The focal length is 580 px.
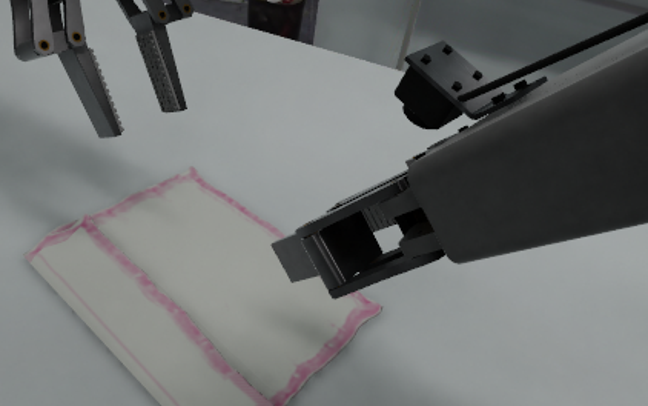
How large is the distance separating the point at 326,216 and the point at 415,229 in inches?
1.40

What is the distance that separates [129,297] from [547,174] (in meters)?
0.323

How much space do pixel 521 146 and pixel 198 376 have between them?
0.897ft

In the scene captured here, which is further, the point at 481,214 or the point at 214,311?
the point at 214,311

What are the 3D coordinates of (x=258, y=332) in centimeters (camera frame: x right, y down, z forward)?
(-4.6, 9.2, 40.4)

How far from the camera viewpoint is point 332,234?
24.1 centimetres

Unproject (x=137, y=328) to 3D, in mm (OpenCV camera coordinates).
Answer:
(-128, 86, 390)

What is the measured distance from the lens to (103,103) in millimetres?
362

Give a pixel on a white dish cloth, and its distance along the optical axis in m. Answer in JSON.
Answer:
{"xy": [208, 351], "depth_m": 0.382}

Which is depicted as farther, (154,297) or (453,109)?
(154,297)

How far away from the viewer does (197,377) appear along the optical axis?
0.367 meters

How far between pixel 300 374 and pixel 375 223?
129mm

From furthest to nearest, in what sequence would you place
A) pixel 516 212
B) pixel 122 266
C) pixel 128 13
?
pixel 122 266 > pixel 128 13 > pixel 516 212

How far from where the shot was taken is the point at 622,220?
0.519 feet

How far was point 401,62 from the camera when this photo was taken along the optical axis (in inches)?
73.91

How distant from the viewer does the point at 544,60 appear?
0.616ft

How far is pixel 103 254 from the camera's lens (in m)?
0.435

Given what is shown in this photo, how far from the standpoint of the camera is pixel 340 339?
1.344 ft
